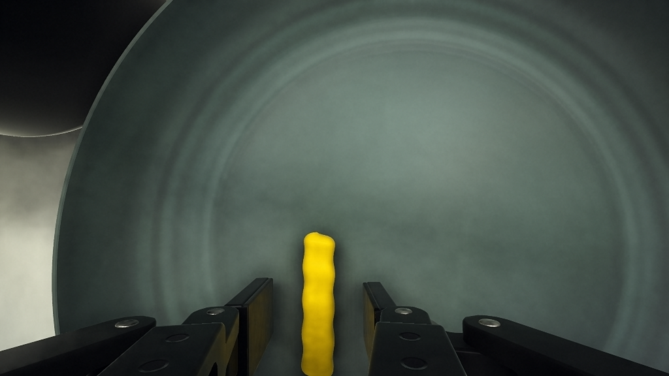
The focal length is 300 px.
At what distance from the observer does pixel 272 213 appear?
0.423 ft

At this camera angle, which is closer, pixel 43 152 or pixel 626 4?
pixel 626 4

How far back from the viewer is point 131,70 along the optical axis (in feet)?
0.345

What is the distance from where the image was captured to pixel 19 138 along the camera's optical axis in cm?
13.9

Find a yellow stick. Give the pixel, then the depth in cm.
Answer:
[321,357], 11.1 cm

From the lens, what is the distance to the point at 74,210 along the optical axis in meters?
0.099

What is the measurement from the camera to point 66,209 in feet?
0.320

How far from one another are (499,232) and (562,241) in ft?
0.088

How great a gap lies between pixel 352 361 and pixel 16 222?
0.524ft

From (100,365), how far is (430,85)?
0.142 meters

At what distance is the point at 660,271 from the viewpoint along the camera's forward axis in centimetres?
12.4

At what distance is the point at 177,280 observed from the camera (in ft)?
0.400

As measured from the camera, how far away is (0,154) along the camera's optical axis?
13.8 cm

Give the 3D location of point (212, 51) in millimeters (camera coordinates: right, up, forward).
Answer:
(-49, 55, 122)

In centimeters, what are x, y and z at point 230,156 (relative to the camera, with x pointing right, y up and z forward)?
(-4.5, 1.4, 13.1)
